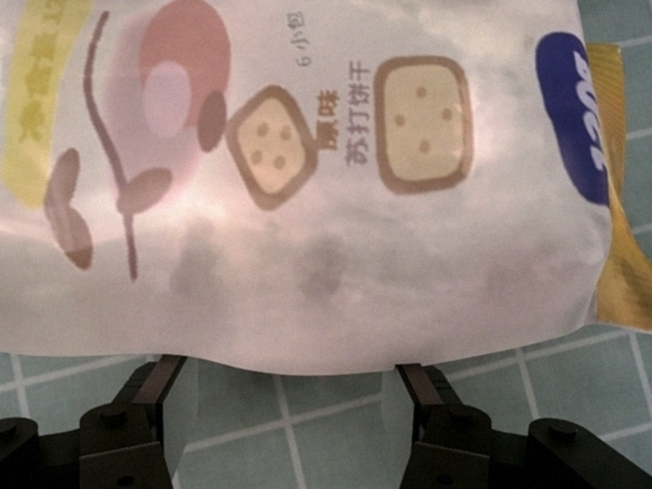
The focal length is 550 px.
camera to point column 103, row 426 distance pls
0.102 metres
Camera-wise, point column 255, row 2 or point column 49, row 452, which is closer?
point column 49, row 452
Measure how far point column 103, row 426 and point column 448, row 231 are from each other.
0.082 metres
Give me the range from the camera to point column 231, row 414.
0.206 metres
